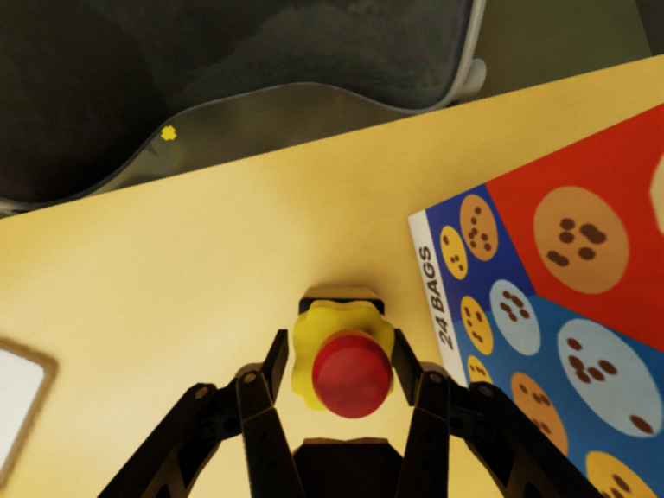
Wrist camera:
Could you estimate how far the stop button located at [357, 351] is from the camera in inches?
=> About 3.6 in from the camera.
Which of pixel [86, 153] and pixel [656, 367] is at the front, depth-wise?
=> Should be pixel [656, 367].
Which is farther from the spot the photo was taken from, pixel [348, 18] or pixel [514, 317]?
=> Pixel [348, 18] is the more distant one.
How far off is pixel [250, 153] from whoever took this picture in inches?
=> It's about 47.4 in away.
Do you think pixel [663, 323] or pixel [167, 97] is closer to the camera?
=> Going with pixel [663, 323].
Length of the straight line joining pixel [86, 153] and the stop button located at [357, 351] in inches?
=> 14.0 in or so.
